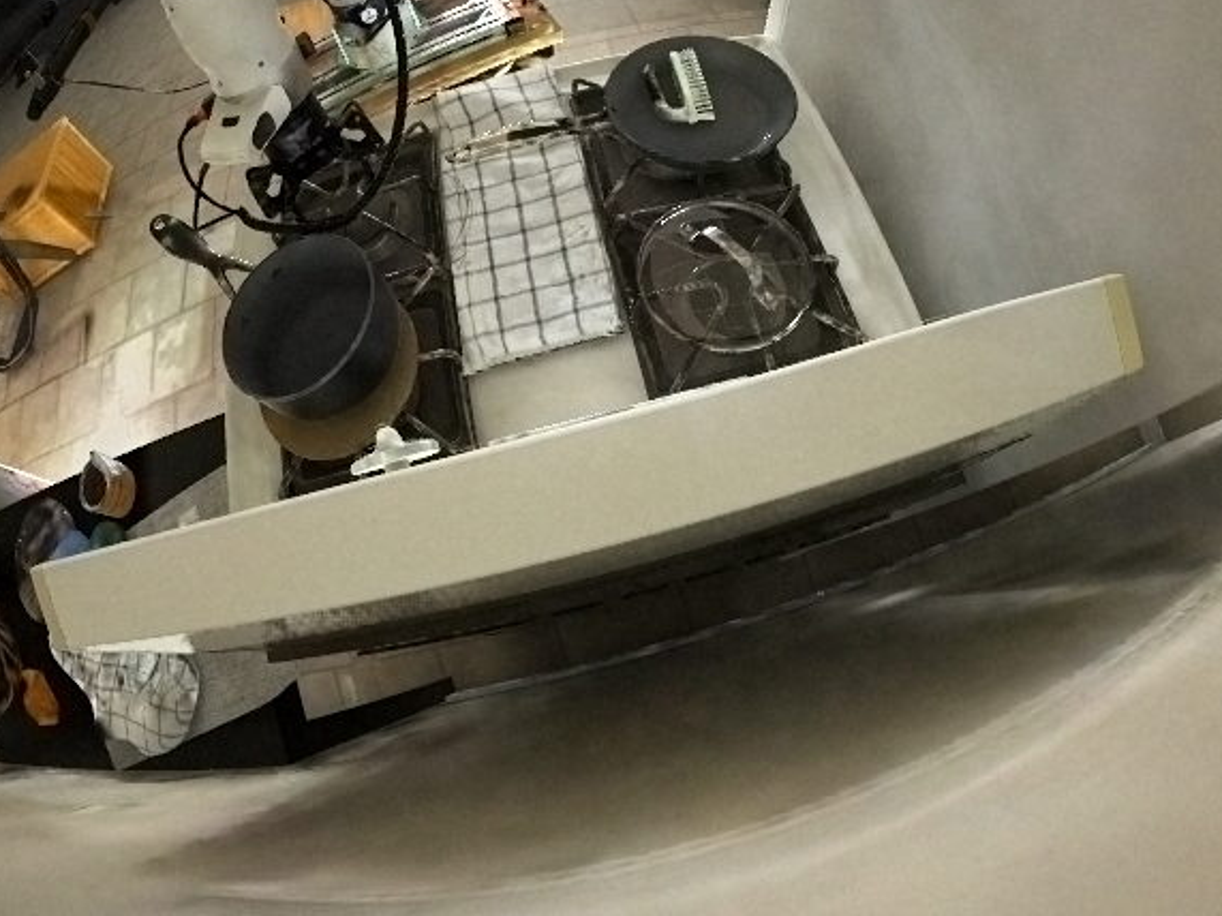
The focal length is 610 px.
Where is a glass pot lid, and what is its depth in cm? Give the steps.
Position in the image: (762, 268)
Edge pixels: (636, 275), (815, 275)
Size in pixels = 815 − 636 = 179 px
Real size ≈ 17.0 cm
Distance = focal length × real size ÷ size in pixels = 610 × 17.0 ÷ 179 = 57.9 cm
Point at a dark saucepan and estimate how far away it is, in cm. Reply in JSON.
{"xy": [319, 362], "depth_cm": 52.3}
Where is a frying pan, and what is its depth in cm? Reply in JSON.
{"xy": [765, 108], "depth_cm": 63.5}
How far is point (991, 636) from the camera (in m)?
0.433
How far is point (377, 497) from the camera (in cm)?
26.5
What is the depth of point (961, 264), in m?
0.545
